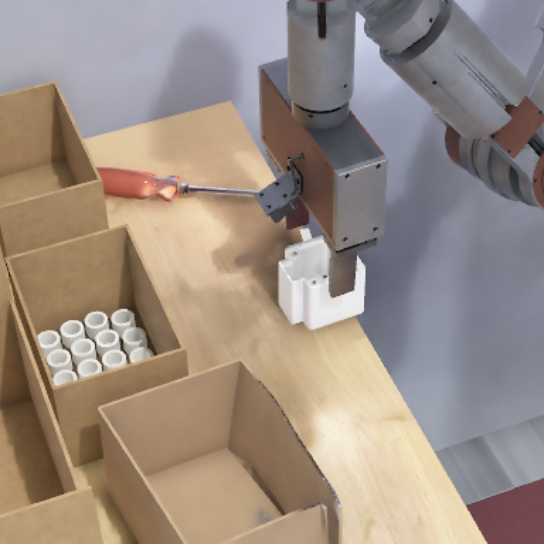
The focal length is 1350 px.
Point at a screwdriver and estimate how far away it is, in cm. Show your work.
Pixel: (136, 189)
Opposite edges: (135, 199), (138, 170)
Apparent span = √((138 − 135)² + (199 − 170)²) = 29 px
Physical span ≈ 2.9 cm
Depth = focal length × physical span ÷ apparent span = 1350 × 2.9 ÷ 29 = 135.0 cm
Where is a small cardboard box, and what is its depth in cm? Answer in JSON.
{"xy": [156, 451], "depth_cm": 109.4}
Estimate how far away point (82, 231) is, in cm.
125.4
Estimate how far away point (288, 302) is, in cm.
121.7
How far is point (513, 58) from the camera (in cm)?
157.9
